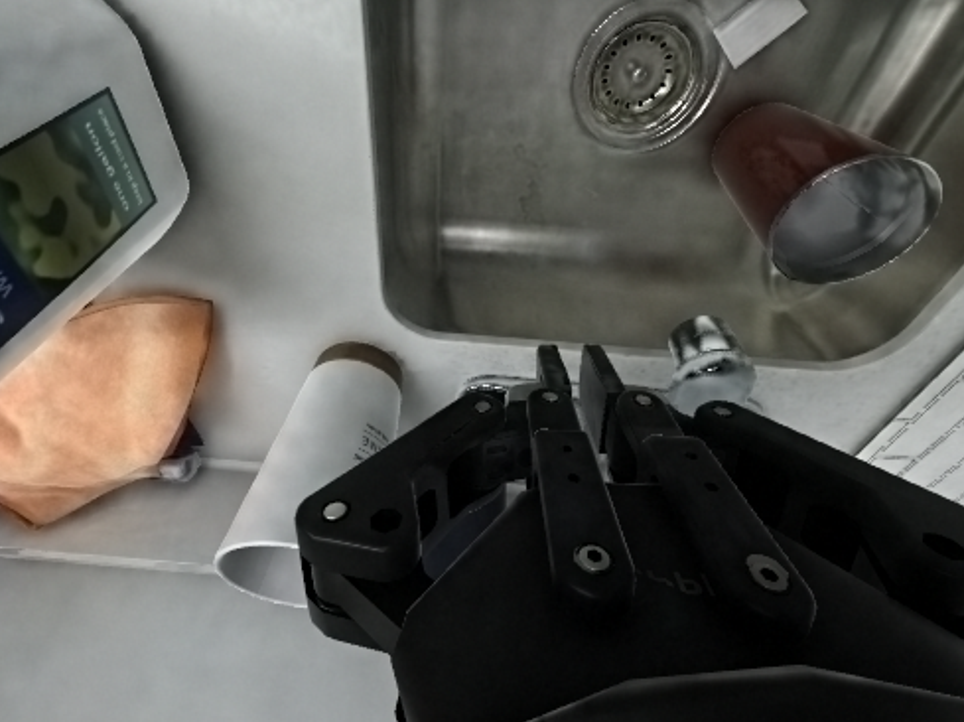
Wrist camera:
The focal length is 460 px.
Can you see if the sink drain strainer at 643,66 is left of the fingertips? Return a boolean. false
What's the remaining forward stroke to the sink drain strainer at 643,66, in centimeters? roughly 29.1 centimeters
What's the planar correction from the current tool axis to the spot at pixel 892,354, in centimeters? right: 26.5 centimeters, then down: 6.3 centimeters
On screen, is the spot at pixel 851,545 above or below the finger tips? below
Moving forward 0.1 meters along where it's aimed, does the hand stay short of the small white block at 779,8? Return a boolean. true
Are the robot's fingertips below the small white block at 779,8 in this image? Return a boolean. true
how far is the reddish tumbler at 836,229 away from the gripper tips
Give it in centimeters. roughly 29.5 centimeters
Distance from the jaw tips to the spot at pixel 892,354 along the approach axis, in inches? roughly 6.8 inches
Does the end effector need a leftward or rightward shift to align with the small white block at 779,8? right
